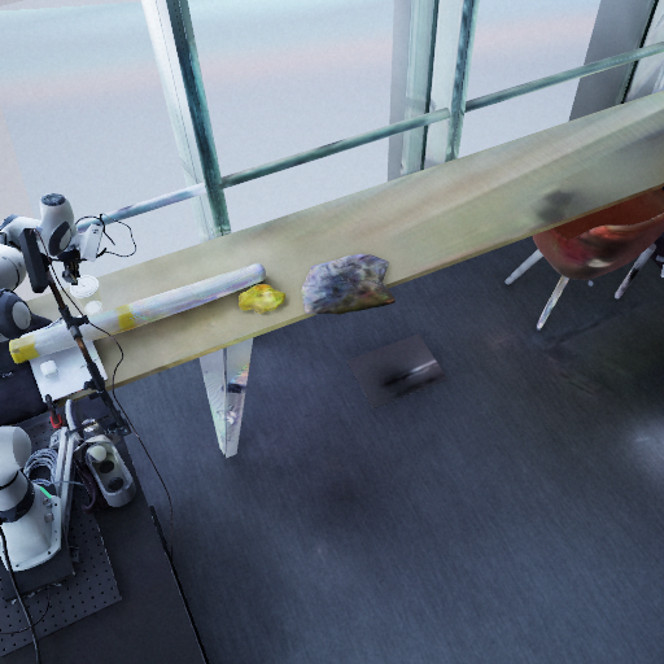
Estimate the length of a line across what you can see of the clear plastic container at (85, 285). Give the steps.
Physical size: about 9.2 cm
Edges: (75, 296), (94, 277)
Size in pixels = sqrt((94 - 75)^2 + (296 - 277)^2) = 27 px
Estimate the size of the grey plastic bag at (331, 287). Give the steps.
Physical size: about 28.3 cm
Edges: (302, 293), (383, 277)
Size in pixels = sqrt((383 - 302)^2 + (293 - 277)^2) = 83 px
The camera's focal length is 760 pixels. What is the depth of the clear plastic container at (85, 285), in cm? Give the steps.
Distance from the camera = focal length * physical size / size in pixels = 760 * 9.2 / 27 = 259.0 cm
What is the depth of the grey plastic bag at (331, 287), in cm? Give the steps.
Distance from the camera = focal length * physical size / size in pixels = 760 * 28.3 / 83 = 259.1 cm
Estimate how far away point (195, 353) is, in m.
2.434
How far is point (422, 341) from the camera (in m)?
3.290
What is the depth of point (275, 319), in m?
2.507
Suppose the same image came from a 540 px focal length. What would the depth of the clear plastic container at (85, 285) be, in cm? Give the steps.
Distance from the camera = focal length * physical size / size in pixels = 540 * 9.2 / 27 = 184.0 cm
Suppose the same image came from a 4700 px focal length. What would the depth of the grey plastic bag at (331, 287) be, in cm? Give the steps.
Distance from the camera = focal length * physical size / size in pixels = 4700 * 28.3 / 83 = 1602.5 cm
